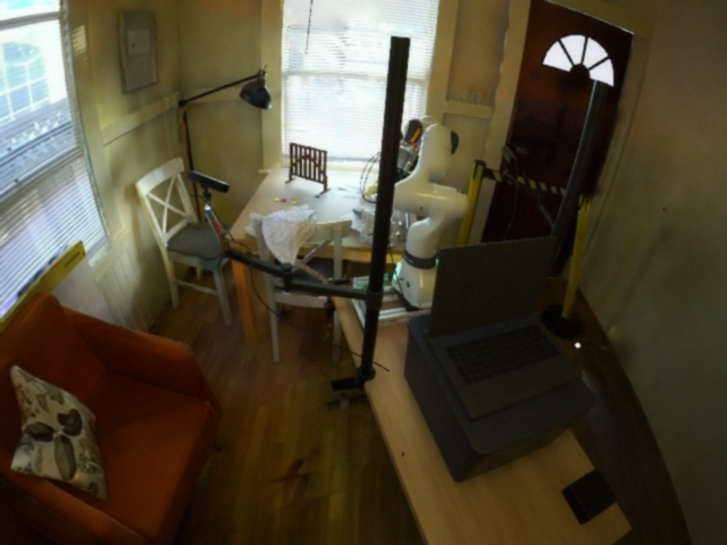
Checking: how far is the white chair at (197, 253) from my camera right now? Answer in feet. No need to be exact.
roughly 6 feet
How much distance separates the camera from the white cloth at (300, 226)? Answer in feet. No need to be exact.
roughly 5 feet
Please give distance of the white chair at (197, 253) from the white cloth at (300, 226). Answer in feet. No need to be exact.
roughly 3 feet
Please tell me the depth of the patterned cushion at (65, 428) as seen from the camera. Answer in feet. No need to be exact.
roughly 3 feet
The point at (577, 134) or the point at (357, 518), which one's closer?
the point at (357, 518)
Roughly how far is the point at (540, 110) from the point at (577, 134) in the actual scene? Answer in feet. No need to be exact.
roughly 1 foot
